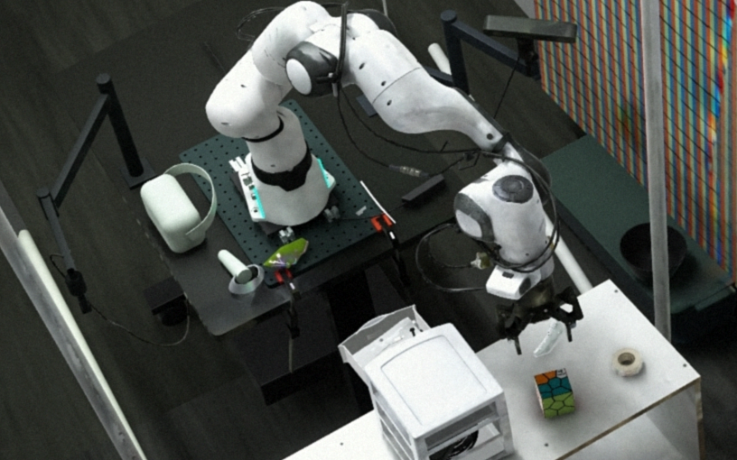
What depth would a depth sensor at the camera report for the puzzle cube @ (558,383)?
3.72 metres
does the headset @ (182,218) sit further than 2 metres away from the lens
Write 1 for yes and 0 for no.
1
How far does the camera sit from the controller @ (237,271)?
4.15 metres
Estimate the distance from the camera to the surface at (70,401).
5.03 metres
